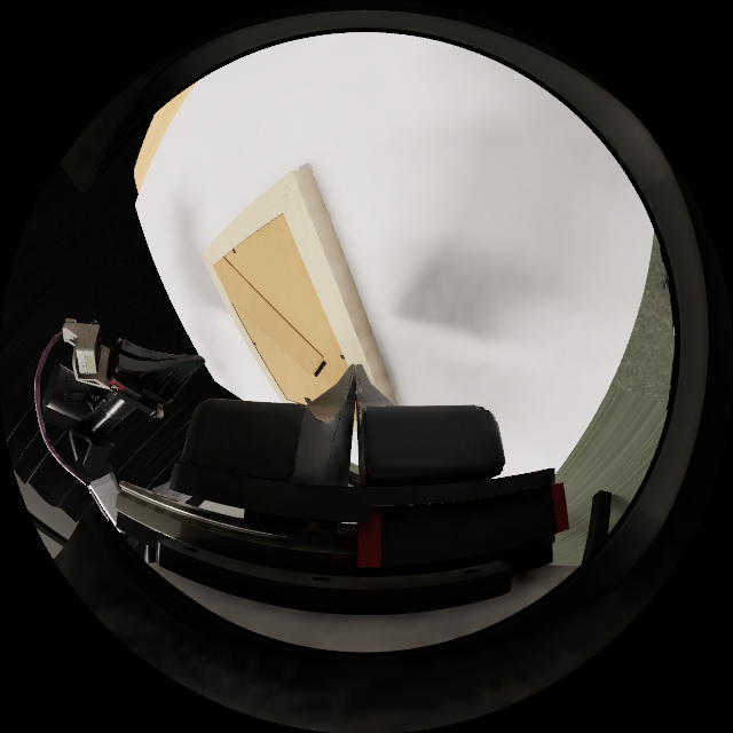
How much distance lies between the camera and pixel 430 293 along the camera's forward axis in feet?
0.48

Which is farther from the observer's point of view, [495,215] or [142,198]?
[142,198]

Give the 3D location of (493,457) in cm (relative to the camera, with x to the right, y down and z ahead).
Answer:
(1.7, 1.2, 3.0)

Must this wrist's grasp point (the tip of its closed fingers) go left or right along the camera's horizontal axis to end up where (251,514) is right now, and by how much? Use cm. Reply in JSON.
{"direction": "left", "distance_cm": 3.1}

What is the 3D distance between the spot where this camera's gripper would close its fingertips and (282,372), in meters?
0.18

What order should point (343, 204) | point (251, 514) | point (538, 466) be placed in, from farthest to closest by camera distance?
point (538, 466) > point (343, 204) > point (251, 514)

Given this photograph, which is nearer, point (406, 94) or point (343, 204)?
point (406, 94)

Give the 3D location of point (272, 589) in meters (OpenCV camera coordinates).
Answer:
(-0.011, 0.026, 0.020)

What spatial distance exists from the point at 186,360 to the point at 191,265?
0.17 m

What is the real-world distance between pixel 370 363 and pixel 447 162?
5.75 inches

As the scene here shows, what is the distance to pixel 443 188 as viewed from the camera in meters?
0.10

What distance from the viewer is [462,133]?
77 mm

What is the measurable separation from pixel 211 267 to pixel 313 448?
0.29 meters

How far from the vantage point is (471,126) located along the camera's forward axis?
7.2cm

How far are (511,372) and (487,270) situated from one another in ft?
0.22

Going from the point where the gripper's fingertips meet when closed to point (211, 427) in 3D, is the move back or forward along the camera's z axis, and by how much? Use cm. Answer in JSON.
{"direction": "back", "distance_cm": 11.1}

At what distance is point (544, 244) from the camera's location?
0.09m

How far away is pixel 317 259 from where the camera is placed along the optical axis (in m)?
0.15

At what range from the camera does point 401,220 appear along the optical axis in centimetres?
12.5

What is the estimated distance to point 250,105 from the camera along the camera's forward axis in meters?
0.10

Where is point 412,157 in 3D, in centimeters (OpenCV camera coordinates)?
(2.4, -10.7, 9.7)

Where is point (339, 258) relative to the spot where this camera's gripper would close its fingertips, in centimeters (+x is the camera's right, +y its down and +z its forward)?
(-1.2, -6.9, 1.4)

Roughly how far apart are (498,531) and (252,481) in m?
0.03

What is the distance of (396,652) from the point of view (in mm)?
8

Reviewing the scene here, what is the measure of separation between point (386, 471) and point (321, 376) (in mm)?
221

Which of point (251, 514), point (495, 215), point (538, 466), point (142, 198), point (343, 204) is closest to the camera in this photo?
point (251, 514)
